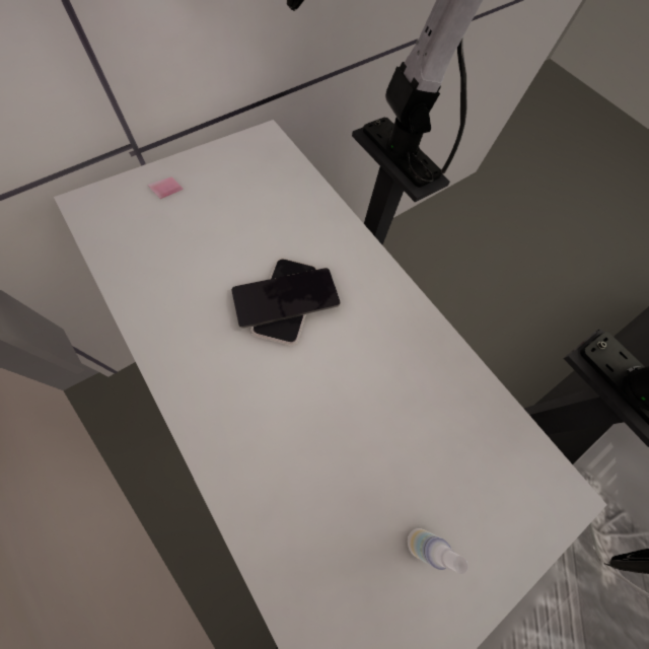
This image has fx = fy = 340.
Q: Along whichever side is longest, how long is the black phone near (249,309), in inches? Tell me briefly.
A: Looks like 6.6 inches.
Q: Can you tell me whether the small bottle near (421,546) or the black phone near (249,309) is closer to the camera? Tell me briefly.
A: the small bottle
